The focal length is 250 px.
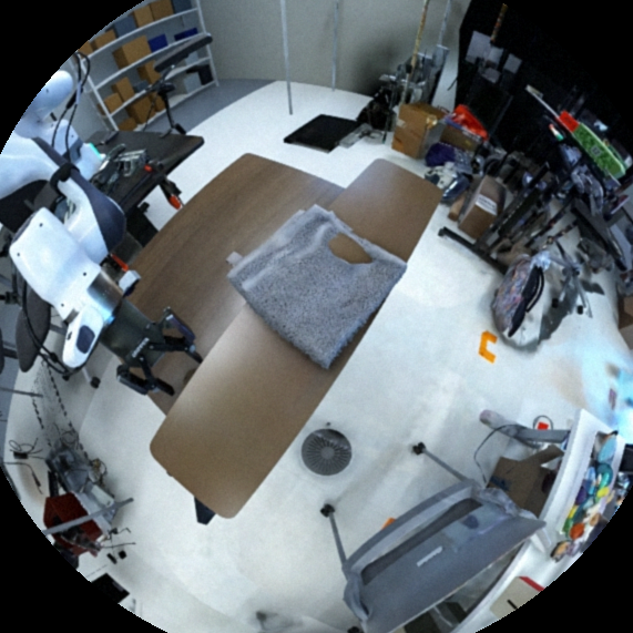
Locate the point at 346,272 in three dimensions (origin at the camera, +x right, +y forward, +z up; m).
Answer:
(0.037, 0.298, 0.055)

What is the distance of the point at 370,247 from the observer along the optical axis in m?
0.322

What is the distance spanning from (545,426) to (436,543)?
1.260 metres

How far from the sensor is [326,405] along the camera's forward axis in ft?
3.452

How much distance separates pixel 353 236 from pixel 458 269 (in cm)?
120.5

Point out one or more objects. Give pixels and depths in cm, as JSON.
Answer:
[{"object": "grey towel", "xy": [292, 277], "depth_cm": 29.9}, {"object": "side chair", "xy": [441, 559], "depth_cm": 31.3}]

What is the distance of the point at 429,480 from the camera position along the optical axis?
919 millimetres

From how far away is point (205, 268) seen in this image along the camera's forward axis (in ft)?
1.540

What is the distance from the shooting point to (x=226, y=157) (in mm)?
1577

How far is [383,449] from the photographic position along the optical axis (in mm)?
982

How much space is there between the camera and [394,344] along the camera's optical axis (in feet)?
3.706

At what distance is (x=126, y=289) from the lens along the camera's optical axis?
310 mm

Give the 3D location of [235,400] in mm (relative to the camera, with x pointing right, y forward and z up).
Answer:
(-96, 270, -100)

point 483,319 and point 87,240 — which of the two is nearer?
point 87,240

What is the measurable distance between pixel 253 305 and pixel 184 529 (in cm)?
142.5

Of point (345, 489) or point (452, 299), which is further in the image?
point (452, 299)

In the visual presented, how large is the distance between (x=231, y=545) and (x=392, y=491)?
2.869ft

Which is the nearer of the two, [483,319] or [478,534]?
[478,534]
